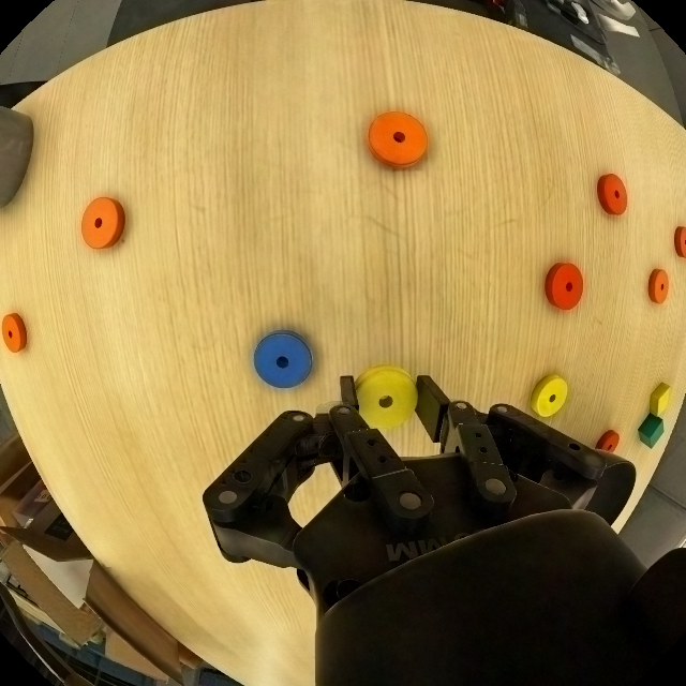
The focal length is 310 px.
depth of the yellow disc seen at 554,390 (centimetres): 21.3
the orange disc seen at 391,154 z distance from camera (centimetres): 15.7
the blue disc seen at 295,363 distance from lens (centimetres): 19.1
